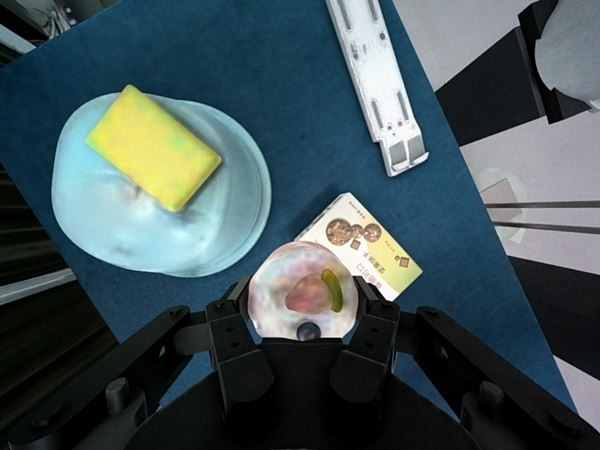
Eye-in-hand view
[INFO] left or right from the fingertips to the white folding stand seen at (400, 152): Right.
[INFO] lateral and vertical gripper move to the yellow sponge block seen at (183, 162): 11.4 cm left, 9.5 cm up.
[INFO] the yellow sponge block seen at (183, 162) ahead of fingertips along the approach axis: 6.7 cm.
[INFO] Vertical end effector aim correction toward the white folding stand seen at (400, 152) (wrist cam): Up.
